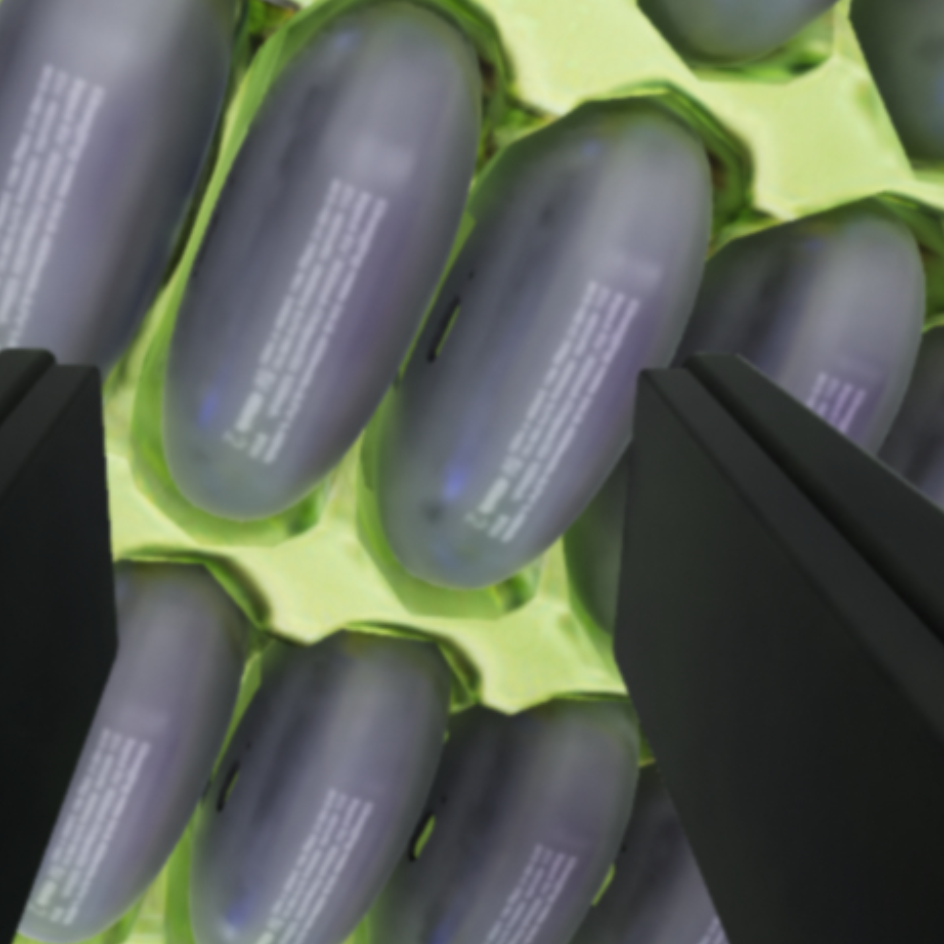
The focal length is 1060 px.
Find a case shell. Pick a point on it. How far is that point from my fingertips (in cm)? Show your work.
Where the fingertips would meet: at (366, 514), depth: about 7.4 cm
Case shell: at (293, 367), depth: about 11.6 cm
Forward = object depth - fingertip depth = 11.6 - 7.4 = 4.2 cm
Right of the fingertips: about -0.7 cm
Down from the fingertips: about -0.9 cm
Distance = sqrt(forward^2 + right^2 + down^2) = sqrt(4.2^2 + (-0.7)^2 + (-0.9)^2) = 4.4 cm
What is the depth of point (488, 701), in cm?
14.6
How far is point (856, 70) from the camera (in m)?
0.12
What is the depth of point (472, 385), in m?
0.12
